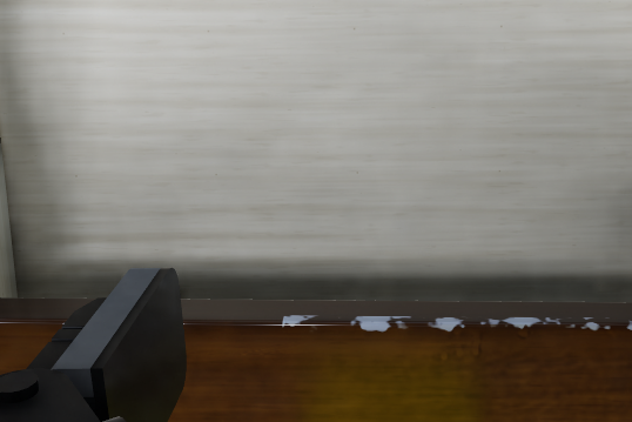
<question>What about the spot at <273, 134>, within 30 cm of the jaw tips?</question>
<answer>yes</answer>
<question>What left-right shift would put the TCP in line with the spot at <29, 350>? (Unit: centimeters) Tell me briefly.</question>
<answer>My estimate is 9.7 cm to the left.</answer>
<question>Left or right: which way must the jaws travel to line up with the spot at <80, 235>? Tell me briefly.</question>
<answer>Left, that's it.</answer>
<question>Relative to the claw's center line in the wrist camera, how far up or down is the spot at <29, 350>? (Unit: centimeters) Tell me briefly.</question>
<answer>Approximately 4.2 cm down.</answer>
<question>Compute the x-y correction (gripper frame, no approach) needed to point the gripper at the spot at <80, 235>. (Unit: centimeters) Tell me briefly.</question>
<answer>Go 11.4 cm to the left and 4.3 cm down.</answer>
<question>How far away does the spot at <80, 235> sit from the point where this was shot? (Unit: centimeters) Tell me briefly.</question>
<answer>Estimated at 31.2 cm.</answer>
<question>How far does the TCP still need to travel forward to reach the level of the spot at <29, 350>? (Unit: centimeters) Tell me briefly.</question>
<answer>Roughly 6.3 cm ahead of the tips.</answer>
